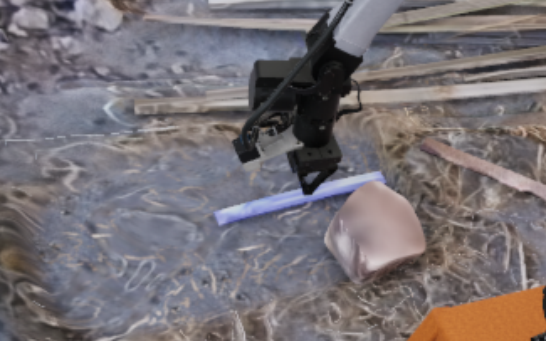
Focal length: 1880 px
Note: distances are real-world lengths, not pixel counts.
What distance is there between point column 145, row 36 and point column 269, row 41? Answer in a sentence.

The direct distance between point column 145, row 36 and point column 269, row 41 works out to 0.2 meters.

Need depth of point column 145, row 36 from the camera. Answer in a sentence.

The z-distance from the camera to point column 145, row 36 is 3.1 meters.

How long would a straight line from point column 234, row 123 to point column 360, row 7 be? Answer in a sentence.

The estimated distance from point column 360, row 7 to point column 234, row 123 is 0.5 meters.

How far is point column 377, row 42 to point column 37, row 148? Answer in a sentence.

Measured in 3D, the distance from point column 377, row 42 to point column 37, row 148 is 0.6 meters.

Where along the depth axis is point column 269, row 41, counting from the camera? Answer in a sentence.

The depth of point column 269, row 41 is 3.0 meters.

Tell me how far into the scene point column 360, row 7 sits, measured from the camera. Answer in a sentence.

The depth of point column 360, row 7 is 2.5 meters.

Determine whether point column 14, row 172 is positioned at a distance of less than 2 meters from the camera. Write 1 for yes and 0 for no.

0

